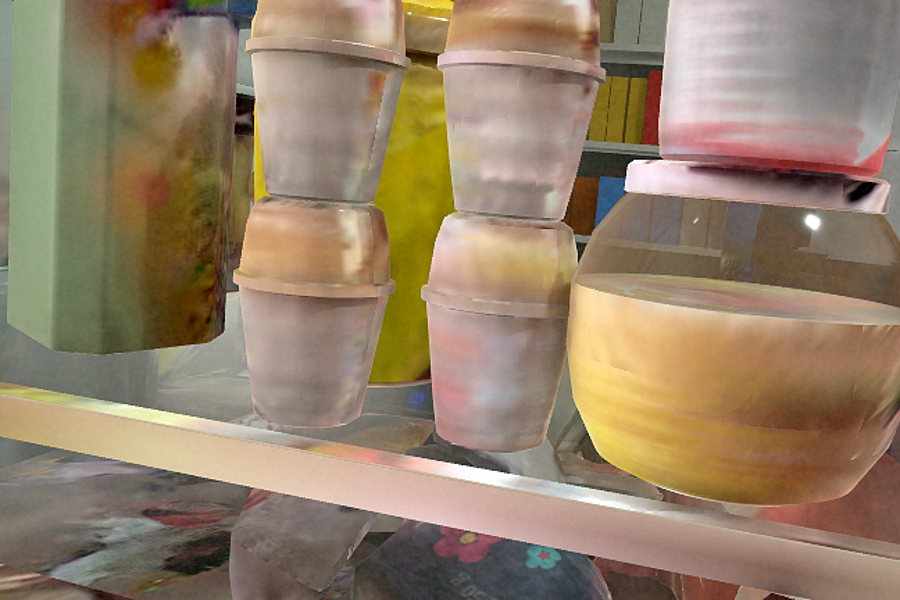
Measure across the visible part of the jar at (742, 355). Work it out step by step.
True span ≈ 12.2 cm
Edges: (730, 504), (756, 202)
Apparent span = sqrt((756 - 730)^2 + (504 - 202)^2) = 303 px
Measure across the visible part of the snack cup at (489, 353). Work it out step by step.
True span ≈ 11.0 cm
Edges: (477, 451), (506, 219)
Apparent span = sqrt((506 - 477)^2 + (451 - 219)^2) = 234 px
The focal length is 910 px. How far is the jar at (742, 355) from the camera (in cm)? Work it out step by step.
Depth = focal length * true span / apparent span = 910 * 12.2 / 303 = 36.6 cm
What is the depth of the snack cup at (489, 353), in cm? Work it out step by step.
Depth = focal length * true span / apparent span = 910 * 11.0 / 234 = 42.8 cm
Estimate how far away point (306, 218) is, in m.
0.421
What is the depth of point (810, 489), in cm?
37.0
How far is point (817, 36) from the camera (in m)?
0.366
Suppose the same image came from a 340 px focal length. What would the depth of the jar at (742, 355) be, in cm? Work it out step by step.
Depth = focal length * true span / apparent span = 340 * 12.2 / 303 = 13.7 cm
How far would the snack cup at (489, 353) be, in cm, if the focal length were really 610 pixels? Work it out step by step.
Depth = focal length * true span / apparent span = 610 * 11.0 / 234 = 28.7 cm
